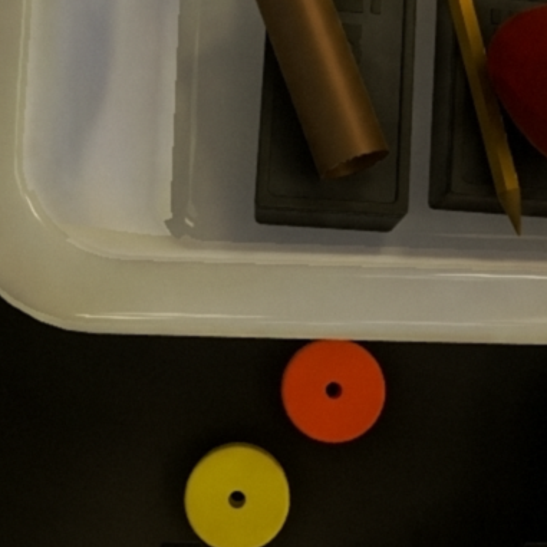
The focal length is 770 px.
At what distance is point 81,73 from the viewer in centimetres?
19.5

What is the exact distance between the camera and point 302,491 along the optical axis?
0.259 metres

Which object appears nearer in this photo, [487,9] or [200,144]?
[487,9]

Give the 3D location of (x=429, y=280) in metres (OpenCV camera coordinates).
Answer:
(0.033, 0.002, 0.164)

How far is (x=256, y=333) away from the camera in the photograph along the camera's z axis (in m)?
0.166

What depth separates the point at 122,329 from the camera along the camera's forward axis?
165 mm

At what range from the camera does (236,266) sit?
0.538 ft

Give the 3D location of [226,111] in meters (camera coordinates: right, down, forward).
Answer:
(-0.017, -0.056, 0.269)

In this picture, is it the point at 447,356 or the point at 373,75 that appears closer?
the point at 373,75

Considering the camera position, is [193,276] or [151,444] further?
[151,444]

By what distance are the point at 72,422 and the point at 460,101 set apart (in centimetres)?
16.4

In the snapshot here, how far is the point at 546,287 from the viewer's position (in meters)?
0.164

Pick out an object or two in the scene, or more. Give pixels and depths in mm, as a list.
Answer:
- yellow disc [227, 531]: 246 mm
- orange disc [300, 375]: 252 mm

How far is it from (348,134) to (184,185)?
0.073 metres

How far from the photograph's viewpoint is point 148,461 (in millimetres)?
260

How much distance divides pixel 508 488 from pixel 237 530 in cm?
9.2

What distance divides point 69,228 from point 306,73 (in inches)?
3.40

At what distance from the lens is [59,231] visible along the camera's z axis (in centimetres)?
16.5
